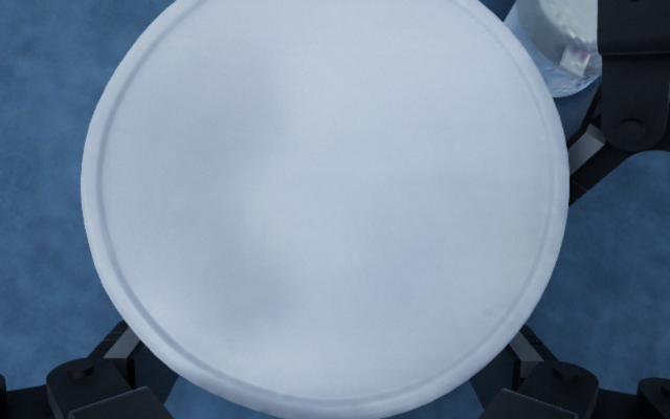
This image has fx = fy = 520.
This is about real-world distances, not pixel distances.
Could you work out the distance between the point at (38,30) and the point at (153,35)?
0.159m
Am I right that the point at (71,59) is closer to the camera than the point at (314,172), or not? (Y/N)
N
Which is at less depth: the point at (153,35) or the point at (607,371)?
the point at (153,35)
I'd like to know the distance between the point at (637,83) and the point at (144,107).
0.101m
